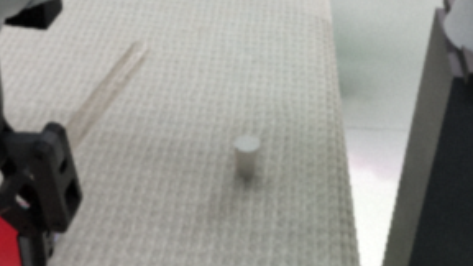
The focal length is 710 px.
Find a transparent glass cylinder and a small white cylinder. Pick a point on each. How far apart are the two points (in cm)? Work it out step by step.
Transparent glass cylinder: at (102, 97), depth: about 58.1 cm
Small white cylinder: at (248, 145), depth: about 53.1 cm
Difference across the image: about 12.7 cm
Depth difference = 58.1 - 53.1 = 5.0 cm
Straight-line distance = sqrt(difference across the image^2 + depth difference^2) = sqrt(12.7^2 + 5.0^2) = 13.6 cm
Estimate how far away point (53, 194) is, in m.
0.38
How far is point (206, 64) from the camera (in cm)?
66.9
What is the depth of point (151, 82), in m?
0.64
